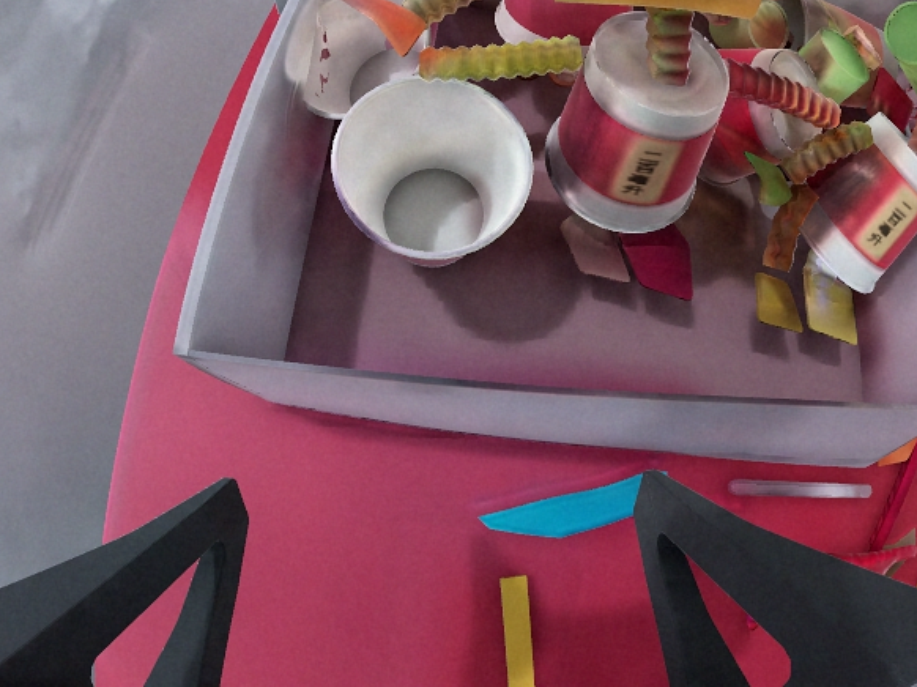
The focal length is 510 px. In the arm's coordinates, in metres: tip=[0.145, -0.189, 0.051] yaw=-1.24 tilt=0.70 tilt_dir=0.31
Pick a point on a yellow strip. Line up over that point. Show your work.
Yellow strip: at (514, 645)
Going straight down, the gripper lands at: (437, 479)
Error right in the picture ≈ 0.035 m
Error up in the picture ≈ -0.085 m
Picture right, in the arm's axes = (cos(yaw), sin(yaw)) = (cos(-1.24), sin(-1.24)) = (0.325, -0.946)
Picture up, in the arm's axes = (-sin(yaw), cos(yaw)) = (0.946, 0.325)
Move = error right × picture right + error up × picture up = 0.035 × (0.325, -0.946) + (-0.085) × (0.946, 0.325) = (-0.069, -0.061) m
Target = tip + move = (0.145, -0.189) + (-0.069, -0.061) = (0.076, -0.250) m
Length of the move = √((-0.069)² + (-0.061)²) = 0.092 m
Lined up before moving (within 0.02 m)? 0.092 ≥ 0.02, so no
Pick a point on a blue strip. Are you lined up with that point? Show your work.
Blue strip: at (591, 509)
Going straight down, the gripper lands at: (437, 479)
Error right in the picture ≈ 0.074 m
Error up in the picture ≈ -0.019 m
Picture right, in the arm's axes = (cos(yaw), sin(yaw)) = (cos(-1.24), sin(-1.24)) = (0.325, -0.946)
Picture up, in the arm's axes = (-sin(yaw), cos(yaw)) = (0.946, 0.325)
Move = error right × picture right + error up × picture up = 0.074 × (0.325, -0.946) + (-0.019) × (0.946, 0.325) = (0.006, -0.076) m
Target = tip + move = (0.145, -0.189) + (0.006, -0.076) = (0.151, -0.265) m
Length of the move = √(0.006² + (-0.076)²) = 0.076 m
Lined up (within 0.02 m)? 0.076 ≥ 0.02, so no
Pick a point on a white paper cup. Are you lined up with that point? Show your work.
White paper cup: at (389, 152)
Going straight down, the gripper lands at: (437, 479)
Error right in the picture ≈ -0.020 m
Error up in the picture ≈ 0.147 m
Picture right, in the arm's axes = (cos(yaw), sin(yaw)) = (cos(-1.24), sin(-1.24)) = (0.325, -0.946)
Picture up, in the arm's axes = (-sin(yaw), cos(yaw)) = (0.946, 0.325)
Move = error right × picture right + error up × picture up = -0.020 × (0.325, -0.946) + 0.147 × (0.946, 0.325) = (0.133, 0.067) m
Target = tip + move = (0.145, -0.189) + (0.133, 0.067) = (0.278, -0.122) m
Length of the move = √(0.133² + 0.067²) = 0.149 m
Lined up (within 0.02 m)? 0.149 ≥ 0.02, so no
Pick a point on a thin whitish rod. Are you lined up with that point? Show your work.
Thin whitish rod: at (824, 490)
Going straight down, the gripper lands at: (437, 479)
Error right in the picture ≈ 0.219 m
Error up in the picture ≈ -0.029 m
Picture right, in the arm's axes = (cos(yaw), sin(yaw)) = (cos(-1.24), sin(-1.24)) = (0.325, -0.946)
Picture up, in the arm's axes = (-sin(yaw), cos(yaw)) = (0.946, 0.325)
Move = error right × picture right + error up × picture up = 0.219 × (0.325, -0.946) + (-0.029) × (0.946, 0.325) = (0.044, -0.217) m
Target = tip + move = (0.145, -0.189) + (0.044, -0.217) = (0.189, -0.406) m
Length of the move = √(0.044² + (-0.217)²) = 0.221 m
Lined up (within 0.02 m)? 0.221 ≥ 0.02, so no
